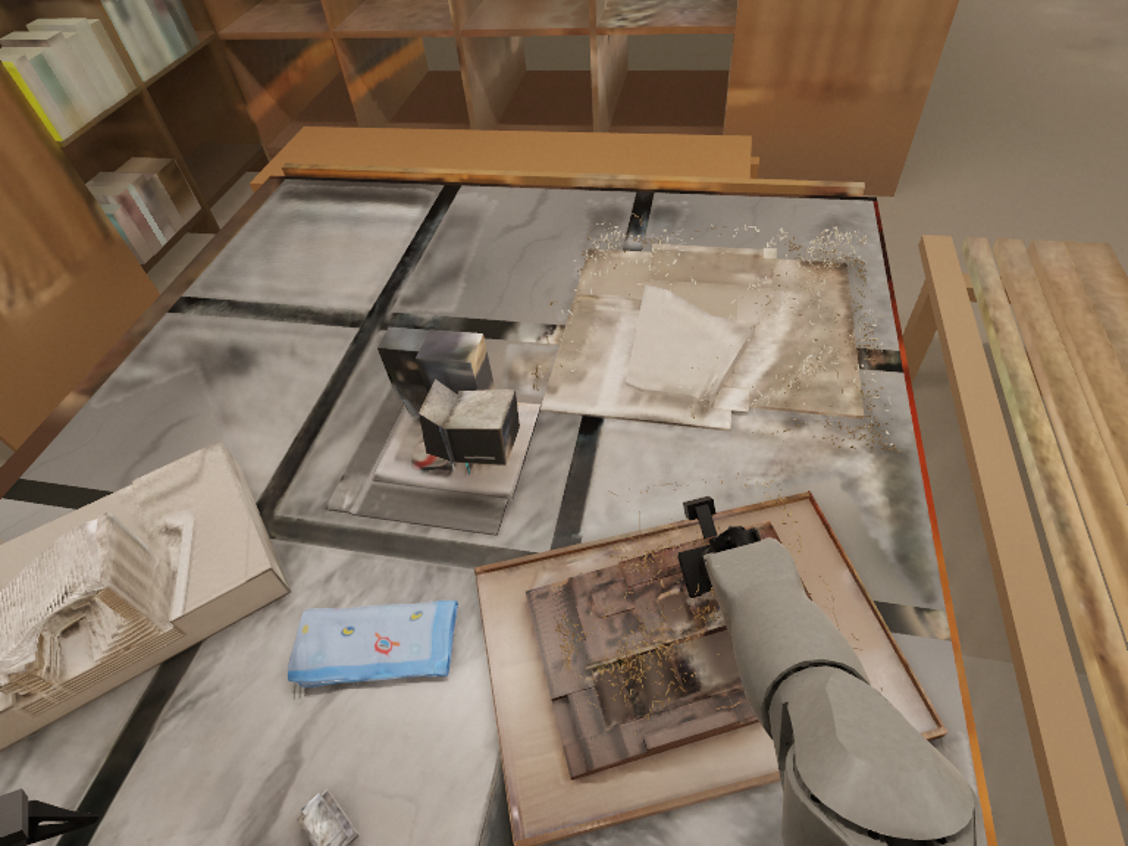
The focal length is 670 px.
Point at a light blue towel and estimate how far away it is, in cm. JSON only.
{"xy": [316, 655], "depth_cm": 105.9}
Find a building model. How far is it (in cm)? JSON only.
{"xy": [432, 434], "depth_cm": 119.4}
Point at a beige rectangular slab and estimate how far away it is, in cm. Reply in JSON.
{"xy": [743, 331], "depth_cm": 146.5}
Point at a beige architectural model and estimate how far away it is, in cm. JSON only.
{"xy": [141, 601], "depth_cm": 101.5}
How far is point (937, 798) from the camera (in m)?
0.403
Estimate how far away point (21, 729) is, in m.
1.029
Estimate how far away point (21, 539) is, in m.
1.188
